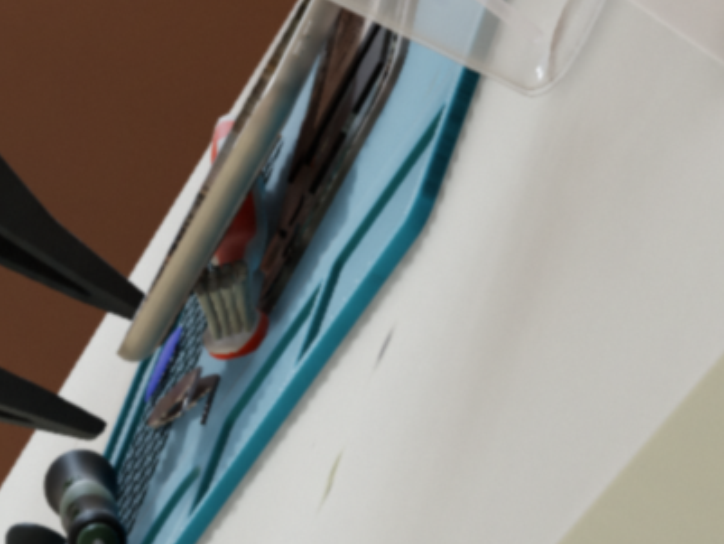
Straight-line distance, the phone back cover at (x=259, y=111) to pixel (x=163, y=472): 125 millimeters.
Measured from the camera, the dark green screwdriver at (x=83, y=472) is 970 millimeters away.
The depth of the curved tweezers at (x=170, y=407) is 925 millimeters.
The camera's distance to pixel (x=441, y=398) comes out to 620 millimeters.
The range offset of the phone back cover at (x=259, y=111) beyond pixel (x=538, y=300) is 238 millimeters.
Along the camera's viewing axis, pixel (x=457, y=78) is 730 millimeters out.
The scene depth at pixel (x=163, y=472) is 913 millimeters.
The direct distance between the curved tweezers at (x=170, y=407) and the dark green screwdriver at (x=83, y=472) works out to 53 millimeters.
